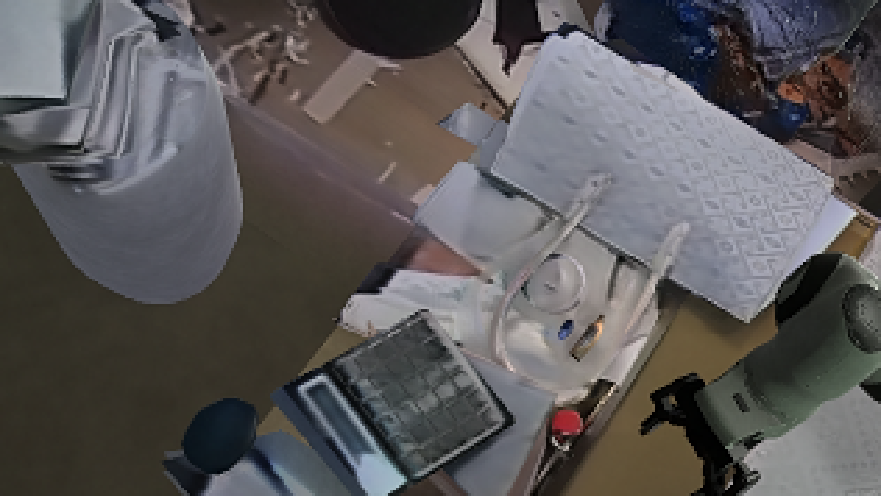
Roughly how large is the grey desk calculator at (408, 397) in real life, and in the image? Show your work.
Real span ≈ 20.1 cm
Edge pixels: (317, 455), (467, 361)
Span in the image = √((467 - 317)² + (455 - 361)²) = 177 px
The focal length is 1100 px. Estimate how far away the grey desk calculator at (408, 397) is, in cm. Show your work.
Distance from the camera = focal length × real span / span in the image = 1100 × 20.1 / 177 = 124.9 cm
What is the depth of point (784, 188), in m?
1.530
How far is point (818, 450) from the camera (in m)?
1.411
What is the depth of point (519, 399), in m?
1.297
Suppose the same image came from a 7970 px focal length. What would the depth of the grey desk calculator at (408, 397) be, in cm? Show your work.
Distance from the camera = focal length × real span / span in the image = 7970 × 20.1 / 177 = 905.1 cm
